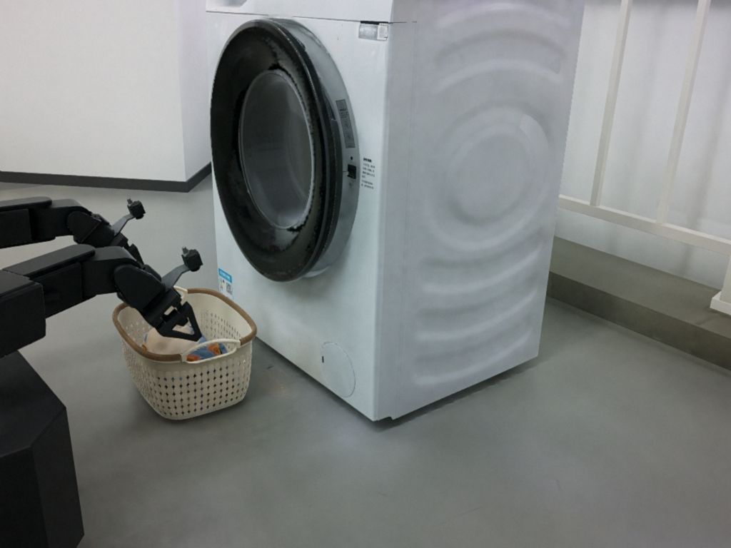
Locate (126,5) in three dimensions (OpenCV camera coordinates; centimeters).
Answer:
(-89.9, -101.2, 259.4)

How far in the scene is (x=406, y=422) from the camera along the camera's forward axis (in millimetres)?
1323

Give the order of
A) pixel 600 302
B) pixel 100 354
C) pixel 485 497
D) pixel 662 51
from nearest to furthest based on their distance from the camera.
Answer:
pixel 485 497 < pixel 100 354 < pixel 600 302 < pixel 662 51

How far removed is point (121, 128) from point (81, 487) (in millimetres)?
1966

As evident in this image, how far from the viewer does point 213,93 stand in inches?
55.57

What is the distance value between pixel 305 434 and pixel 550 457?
44.3 cm

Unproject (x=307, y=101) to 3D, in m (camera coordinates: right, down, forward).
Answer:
(-0.094, -0.278, 1.111)

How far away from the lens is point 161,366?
1.233m

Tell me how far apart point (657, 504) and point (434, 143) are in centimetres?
69.5

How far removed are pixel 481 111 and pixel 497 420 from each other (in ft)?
1.927

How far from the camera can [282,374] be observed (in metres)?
1.477

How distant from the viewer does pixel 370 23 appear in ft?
3.419

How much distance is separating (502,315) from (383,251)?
38.6cm

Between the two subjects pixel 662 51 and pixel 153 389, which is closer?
pixel 153 389

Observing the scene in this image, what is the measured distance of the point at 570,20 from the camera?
1262 mm

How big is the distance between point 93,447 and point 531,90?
1011 mm

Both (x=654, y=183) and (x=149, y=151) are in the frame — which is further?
(x=149, y=151)

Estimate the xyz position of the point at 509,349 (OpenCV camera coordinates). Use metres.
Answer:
(0.306, 0.162, 1.466)

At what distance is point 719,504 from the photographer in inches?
44.53

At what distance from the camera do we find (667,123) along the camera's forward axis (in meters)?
1.946

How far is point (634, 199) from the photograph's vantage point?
2.073m

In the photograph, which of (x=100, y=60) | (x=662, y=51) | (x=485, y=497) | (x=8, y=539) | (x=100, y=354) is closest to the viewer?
(x=8, y=539)

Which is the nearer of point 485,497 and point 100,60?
point 485,497
